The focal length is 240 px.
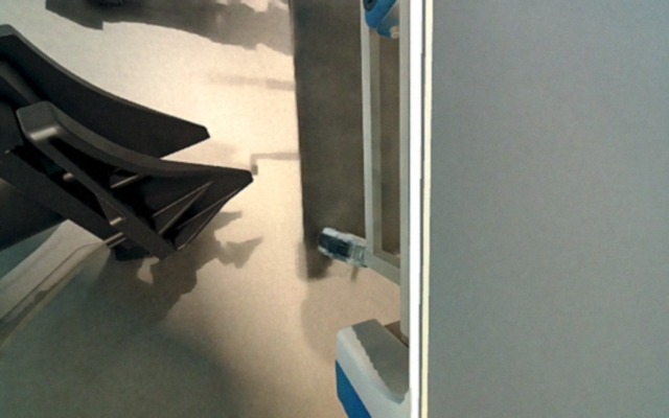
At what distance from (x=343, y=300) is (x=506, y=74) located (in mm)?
744

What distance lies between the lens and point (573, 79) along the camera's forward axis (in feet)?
0.250

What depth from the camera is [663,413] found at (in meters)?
0.065

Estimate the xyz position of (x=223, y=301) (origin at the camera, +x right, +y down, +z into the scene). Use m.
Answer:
(-0.285, 0.236, 0.606)

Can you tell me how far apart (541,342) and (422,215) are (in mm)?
72

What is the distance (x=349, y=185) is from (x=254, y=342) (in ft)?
1.692

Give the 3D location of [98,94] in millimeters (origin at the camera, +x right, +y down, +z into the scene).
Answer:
(-161, -78, 162)

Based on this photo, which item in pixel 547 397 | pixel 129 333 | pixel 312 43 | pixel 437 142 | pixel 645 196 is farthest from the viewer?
pixel 312 43

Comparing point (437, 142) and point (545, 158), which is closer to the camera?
point (545, 158)

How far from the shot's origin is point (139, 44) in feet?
1.602

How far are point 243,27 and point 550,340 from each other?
73.5 cm

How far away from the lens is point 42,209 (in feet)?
0.407

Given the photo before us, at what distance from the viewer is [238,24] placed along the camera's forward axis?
55.7 centimetres

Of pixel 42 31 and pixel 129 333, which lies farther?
pixel 129 333

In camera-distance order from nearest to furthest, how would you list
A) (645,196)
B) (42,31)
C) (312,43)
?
(645,196) < (42,31) < (312,43)

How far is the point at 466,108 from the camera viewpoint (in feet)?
0.361

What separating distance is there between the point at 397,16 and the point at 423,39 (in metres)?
0.150

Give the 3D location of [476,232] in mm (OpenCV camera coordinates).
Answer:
(66, 11, 111)

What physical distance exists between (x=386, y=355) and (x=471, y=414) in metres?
0.115

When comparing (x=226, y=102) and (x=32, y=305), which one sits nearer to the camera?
(x=32, y=305)

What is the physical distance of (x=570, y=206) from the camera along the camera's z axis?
0.261ft

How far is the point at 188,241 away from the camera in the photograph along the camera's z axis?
16.6 centimetres

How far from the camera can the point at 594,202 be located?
0.243ft
